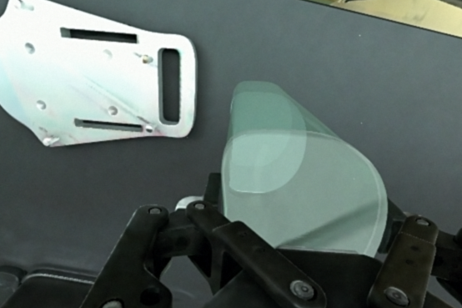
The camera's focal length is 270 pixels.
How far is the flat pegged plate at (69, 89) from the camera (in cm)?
36.1
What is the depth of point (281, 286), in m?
0.075
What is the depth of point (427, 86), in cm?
36.6
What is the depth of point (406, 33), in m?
0.342
